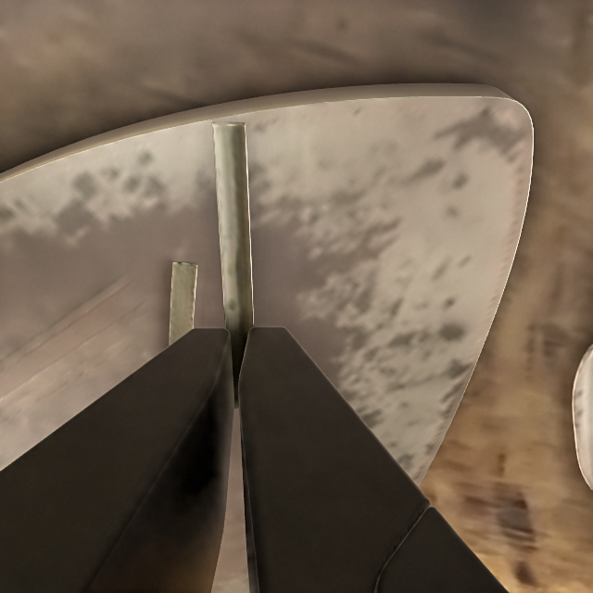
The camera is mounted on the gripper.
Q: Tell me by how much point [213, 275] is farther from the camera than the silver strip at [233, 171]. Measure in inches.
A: Depth difference is 1.2 inches.
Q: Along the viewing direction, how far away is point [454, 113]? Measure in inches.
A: Estimated at 3.1 inches.
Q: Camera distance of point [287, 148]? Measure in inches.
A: About 3.2 inches.
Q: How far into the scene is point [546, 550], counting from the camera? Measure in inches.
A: That's 5.1 inches.
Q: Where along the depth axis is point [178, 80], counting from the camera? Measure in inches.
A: Looks like 3.4 inches.
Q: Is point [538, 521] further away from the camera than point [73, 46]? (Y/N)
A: Y
